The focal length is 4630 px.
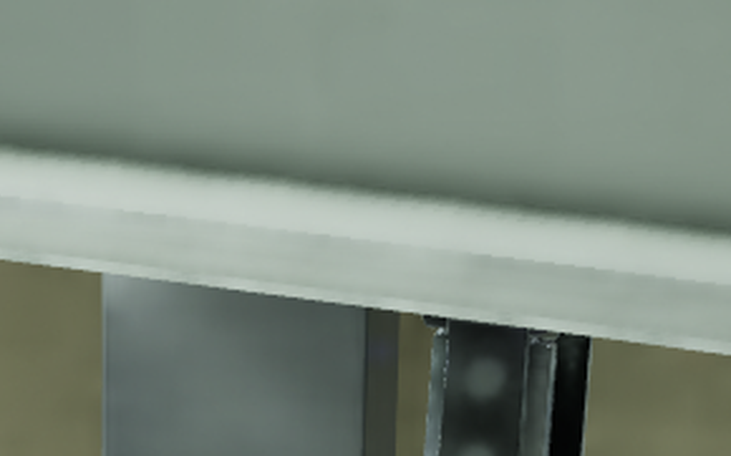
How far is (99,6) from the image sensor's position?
2.336 ft

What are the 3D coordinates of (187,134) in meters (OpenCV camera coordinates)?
(-0.028, -0.014, 0.718)

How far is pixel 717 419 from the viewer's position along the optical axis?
141.1 cm

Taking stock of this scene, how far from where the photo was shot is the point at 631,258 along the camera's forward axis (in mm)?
700

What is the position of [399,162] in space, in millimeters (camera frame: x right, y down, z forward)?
(5, -10, 711)

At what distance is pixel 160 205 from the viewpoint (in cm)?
71.6

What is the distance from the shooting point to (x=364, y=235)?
710 mm

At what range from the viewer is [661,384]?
1.411 m

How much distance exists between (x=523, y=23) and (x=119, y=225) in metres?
0.074

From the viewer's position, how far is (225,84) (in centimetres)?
71.2

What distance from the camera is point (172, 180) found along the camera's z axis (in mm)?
716

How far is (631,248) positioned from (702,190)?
0.045 ft

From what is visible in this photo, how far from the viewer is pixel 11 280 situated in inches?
56.78

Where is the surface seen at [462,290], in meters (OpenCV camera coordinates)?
(0.015, 0.010, 0.713)
